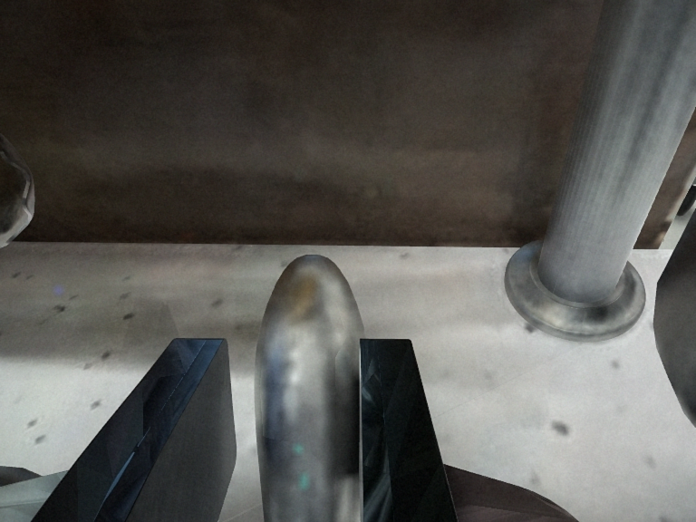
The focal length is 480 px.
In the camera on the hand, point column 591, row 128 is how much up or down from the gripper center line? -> 1.5 inches up
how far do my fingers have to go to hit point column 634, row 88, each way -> 2.7 inches right / 1.8 inches up / 1.7 inches forward
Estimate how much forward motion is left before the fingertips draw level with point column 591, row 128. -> 2.2 inches
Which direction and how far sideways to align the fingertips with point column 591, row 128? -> 2.6 inches right
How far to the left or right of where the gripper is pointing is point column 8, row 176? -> 2.9 inches left
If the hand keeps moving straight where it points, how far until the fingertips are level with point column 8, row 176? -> 2.1 inches
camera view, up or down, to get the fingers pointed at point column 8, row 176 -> up
